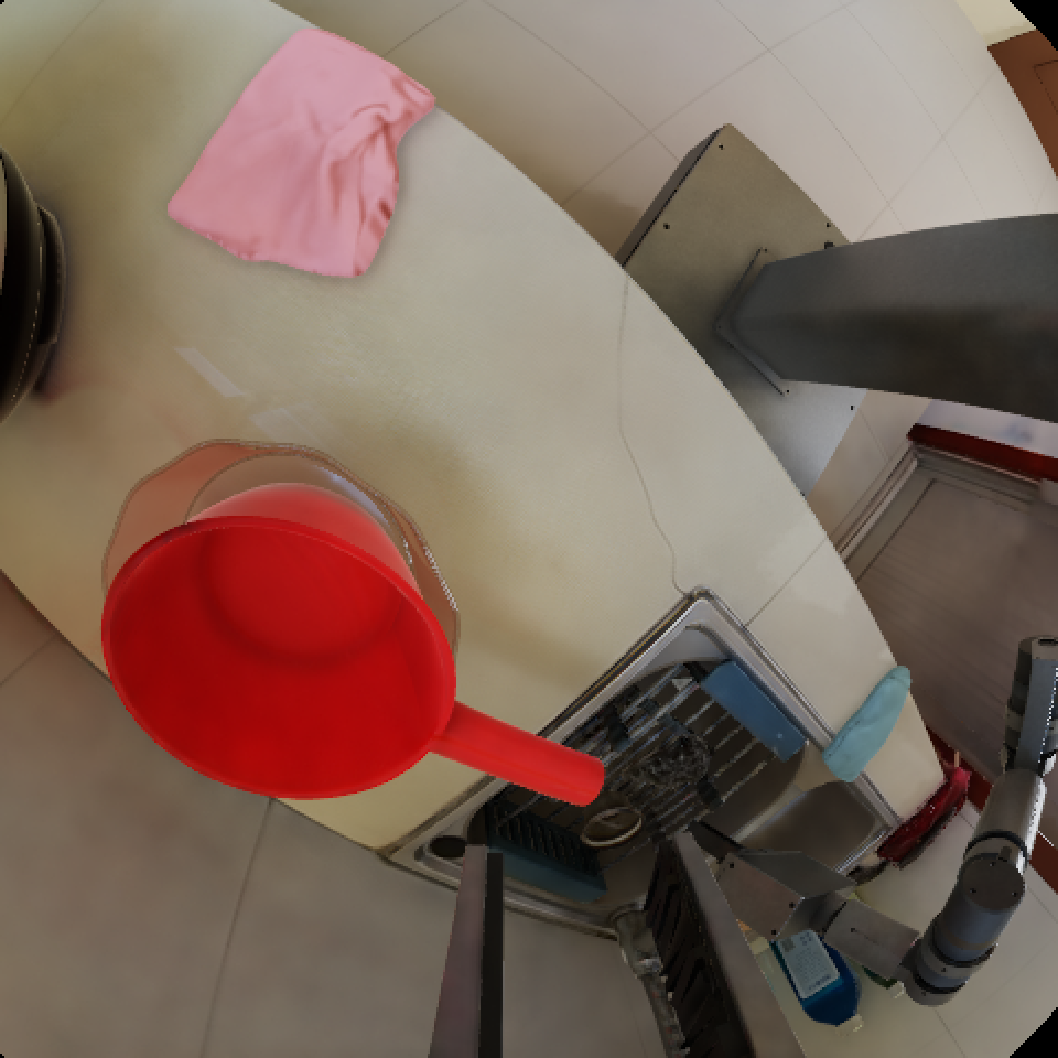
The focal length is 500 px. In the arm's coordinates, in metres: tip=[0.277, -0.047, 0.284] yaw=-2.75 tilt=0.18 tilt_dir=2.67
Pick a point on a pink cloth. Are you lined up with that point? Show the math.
Pink cloth: pixel (283, 168)
Going straight down, the gripper lands at: (483, 512)
Offset right in the image: about -0.121 m
Offset up in the image: about 0.225 m
Image right, in the arm's axes = (cos(yaw), sin(yaw)) = (cos(-2.75), sin(-2.75)) = (-0.924, -0.382)
Image up, in the arm's axes = (-sin(yaw), cos(yaw)) = (0.382, -0.924)
Move = offset right * image right + offset up * image up = -0.121 * (-0.924, -0.382) + 0.225 * (0.382, -0.924) = (0.198, -0.162) m
New position = tip + move = (0.277, -0.047) + (0.198, -0.162) = (0.475, -0.209) m
Length of the move = sqrt(0.198^2 + (-0.162)^2) = 0.256 m
Lined up (within 0.02 m)? 0.256 >= 0.02, so no
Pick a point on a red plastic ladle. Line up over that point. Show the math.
Red plastic ladle: pixel (197, 633)
Going straight down, the gripper lands at: (483, 512)
Offset right in the image: about -0.186 m
Offset up in the image: about -0.056 m
Image right, in the arm's axes = (cos(yaw), sin(yaw)) = (cos(-2.75), sin(-2.75)) = (-0.924, -0.382)
Image up, in the arm's axes = (-sin(yaw), cos(yaw)) = (0.382, -0.924)
Move = offset right * image right + offset up * image up = -0.186 * (-0.924, -0.382) + (-0.056) * (0.382, -0.924) = (0.150, 0.123) m
New position = tip + move = (0.277, -0.047) + (0.150, 0.123) = (0.427, 0.076) m
Length of the move = sqrt(0.150^2 + 0.123^2) = 0.194 m
Lined up already (within 0.02 m)? 0.194 >= 0.02, so no
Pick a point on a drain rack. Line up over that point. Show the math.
Drain rack: pixel (757, 713)
Going straight down, the gripper lands at: (483, 512)
Offset right in the image: about 0.258 m
Offset up in the image: about -0.205 m
Image right, in the arm's axes = (cos(yaw), sin(yaw)) = (cos(-2.75), sin(-2.75)) = (-0.924, -0.382)
Image up, in the arm's axes = (-sin(yaw), cos(yaw)) = (0.382, -0.924)
Move = offset right * image right + offset up * image up = 0.258 * (-0.924, -0.382) + (-0.205) * (0.382, -0.924) = (-0.317, 0.091) m
New position = tip + move = (0.277, -0.047) + (-0.317, 0.091) = (-0.040, 0.044) m
Length of the move = sqrt((-0.317)^2 + 0.091^2) = 0.330 m
Lined up already (within 0.02 m)? 0.330 >= 0.02, so no
